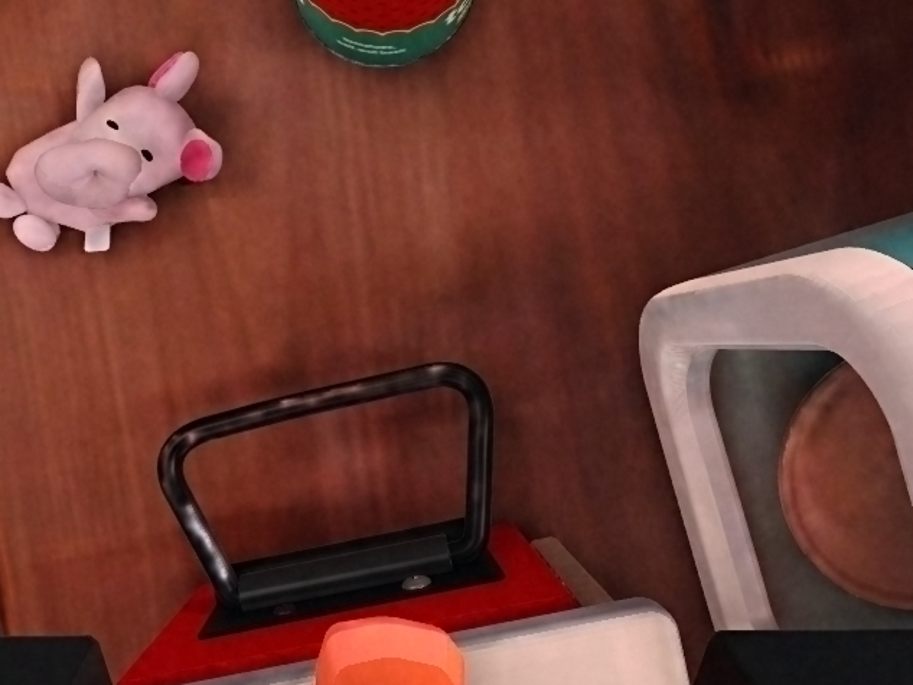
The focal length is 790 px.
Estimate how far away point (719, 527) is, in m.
0.242
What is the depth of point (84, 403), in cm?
27.8
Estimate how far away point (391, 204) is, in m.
0.272
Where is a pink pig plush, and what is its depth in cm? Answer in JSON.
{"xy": [142, 157], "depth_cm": 25.2}
